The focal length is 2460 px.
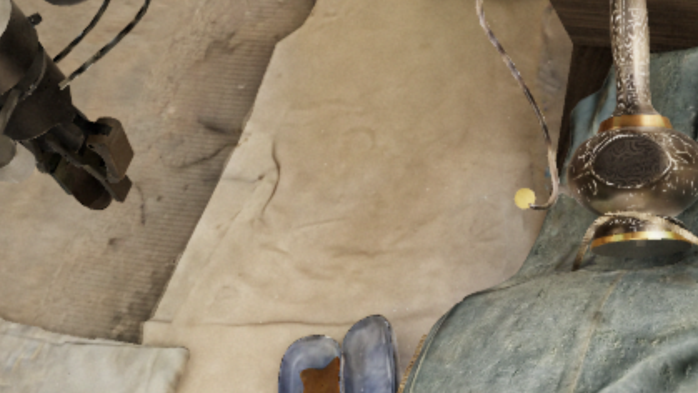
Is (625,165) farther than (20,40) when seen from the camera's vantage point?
No

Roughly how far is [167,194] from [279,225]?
14.2 cm

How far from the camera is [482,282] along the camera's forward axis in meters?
2.233

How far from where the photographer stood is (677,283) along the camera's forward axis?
71.89 inches

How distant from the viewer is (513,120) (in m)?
2.320

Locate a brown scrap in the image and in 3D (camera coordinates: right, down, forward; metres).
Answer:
[314,387], at (-0.032, 0.173, 2.236)

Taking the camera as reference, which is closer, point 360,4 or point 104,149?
point 104,149

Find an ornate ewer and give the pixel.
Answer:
[657,177]

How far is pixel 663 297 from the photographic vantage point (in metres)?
1.813

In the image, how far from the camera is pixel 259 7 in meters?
2.532

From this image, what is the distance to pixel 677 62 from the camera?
1.984 metres

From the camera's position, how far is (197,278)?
7.761 feet

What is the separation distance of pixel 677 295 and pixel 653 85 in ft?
0.762

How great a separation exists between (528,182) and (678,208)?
16.70 inches

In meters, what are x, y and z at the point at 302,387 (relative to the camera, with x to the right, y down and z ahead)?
(-0.043, 0.174, 2.245)

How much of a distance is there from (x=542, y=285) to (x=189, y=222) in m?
0.635

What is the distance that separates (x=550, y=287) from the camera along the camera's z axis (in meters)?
1.847

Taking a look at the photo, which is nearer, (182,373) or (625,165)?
(625,165)

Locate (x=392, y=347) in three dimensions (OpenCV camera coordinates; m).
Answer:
(0.039, 0.134, 2.188)
